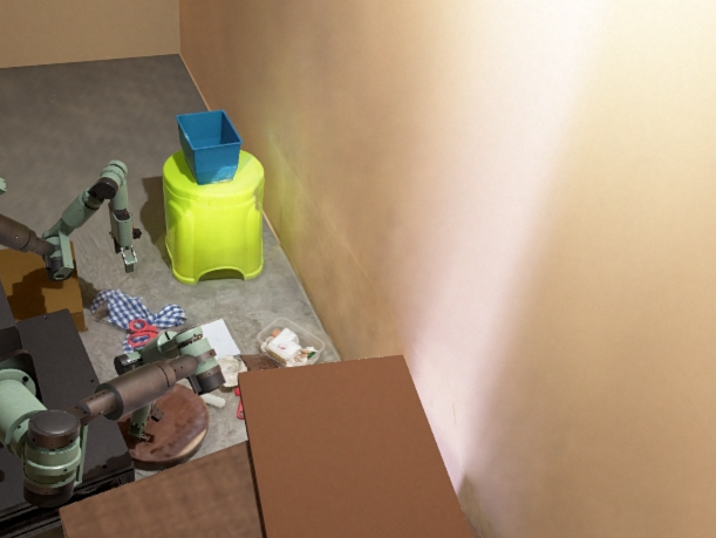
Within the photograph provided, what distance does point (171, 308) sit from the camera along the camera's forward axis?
8.475ft

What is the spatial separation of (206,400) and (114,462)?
59.7 centimetres

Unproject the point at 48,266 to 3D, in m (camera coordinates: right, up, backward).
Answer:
(-0.843, 0.006, -2.191)

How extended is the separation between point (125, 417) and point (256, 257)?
755mm

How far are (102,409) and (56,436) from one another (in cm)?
11.6

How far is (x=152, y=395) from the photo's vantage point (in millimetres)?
1550

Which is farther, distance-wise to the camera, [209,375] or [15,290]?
[15,290]

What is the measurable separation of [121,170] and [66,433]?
93.9 cm

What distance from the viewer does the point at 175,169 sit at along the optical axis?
262.9 cm

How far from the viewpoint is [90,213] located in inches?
85.95

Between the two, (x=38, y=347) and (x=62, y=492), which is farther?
(x=38, y=347)

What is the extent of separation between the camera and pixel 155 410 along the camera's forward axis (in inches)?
83.81

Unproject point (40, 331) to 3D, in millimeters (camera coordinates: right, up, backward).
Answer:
(-806, -157, -2041)

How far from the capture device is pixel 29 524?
1752 millimetres

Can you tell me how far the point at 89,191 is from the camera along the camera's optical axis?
2.15 meters

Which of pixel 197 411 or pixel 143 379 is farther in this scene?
pixel 197 411

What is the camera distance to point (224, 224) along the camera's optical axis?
8.623ft
